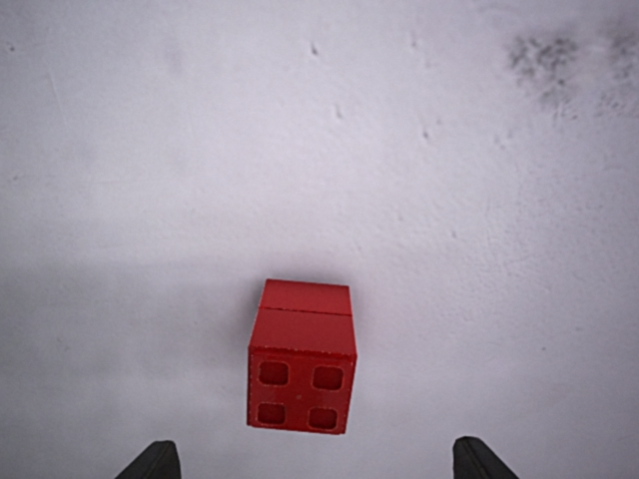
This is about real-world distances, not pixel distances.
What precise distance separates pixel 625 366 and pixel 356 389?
105mm

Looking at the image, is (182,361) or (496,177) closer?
(496,177)

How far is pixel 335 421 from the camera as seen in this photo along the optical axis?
0.122 meters

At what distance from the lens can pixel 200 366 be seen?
16.6 centimetres

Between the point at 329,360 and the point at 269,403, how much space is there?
2.5 cm

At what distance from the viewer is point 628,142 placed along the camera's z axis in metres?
0.129

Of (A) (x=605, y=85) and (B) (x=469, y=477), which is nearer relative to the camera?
(B) (x=469, y=477)

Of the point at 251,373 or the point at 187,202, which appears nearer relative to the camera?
the point at 251,373

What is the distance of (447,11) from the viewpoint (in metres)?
0.115

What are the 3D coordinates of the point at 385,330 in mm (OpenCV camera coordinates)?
(25, 35, 158)

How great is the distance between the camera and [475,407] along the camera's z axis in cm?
17.3

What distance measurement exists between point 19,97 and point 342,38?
0.103m

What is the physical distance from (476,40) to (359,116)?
38 millimetres

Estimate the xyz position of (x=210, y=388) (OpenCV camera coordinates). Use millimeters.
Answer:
(-47, 64, 170)

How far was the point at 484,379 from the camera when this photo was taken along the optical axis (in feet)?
0.547

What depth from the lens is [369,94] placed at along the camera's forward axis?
0.406ft

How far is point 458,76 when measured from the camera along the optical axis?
12.2 centimetres

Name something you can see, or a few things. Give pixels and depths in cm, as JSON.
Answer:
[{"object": "red toy building brick", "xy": [308, 394], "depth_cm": 11.7}]
